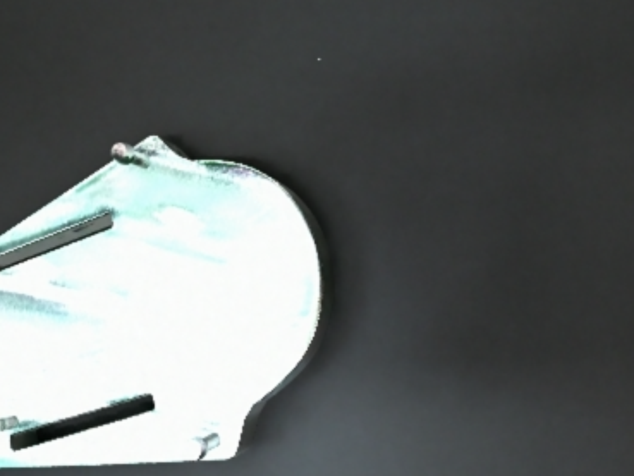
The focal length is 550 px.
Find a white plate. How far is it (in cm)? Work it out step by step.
Pixel: (251, 274)
Edges: (116, 144), (129, 463)
Size in pixels = √((129 - 116)² + (463 - 144)²) = 319 px
True size ≈ 17.7 cm
Depth = focal length × true size / size in pixels = 550 × 17.7 / 319 = 30.5 cm
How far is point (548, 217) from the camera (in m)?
0.283
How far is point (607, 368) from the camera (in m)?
0.271
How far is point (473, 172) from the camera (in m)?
0.294
